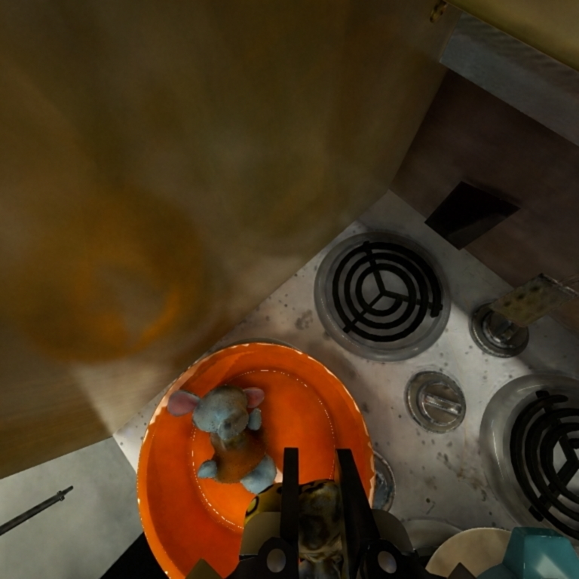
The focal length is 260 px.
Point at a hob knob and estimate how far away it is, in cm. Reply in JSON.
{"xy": [430, 398], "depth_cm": 22.1}
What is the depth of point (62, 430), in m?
0.16
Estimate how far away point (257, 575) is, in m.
0.07
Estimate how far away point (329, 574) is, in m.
0.10
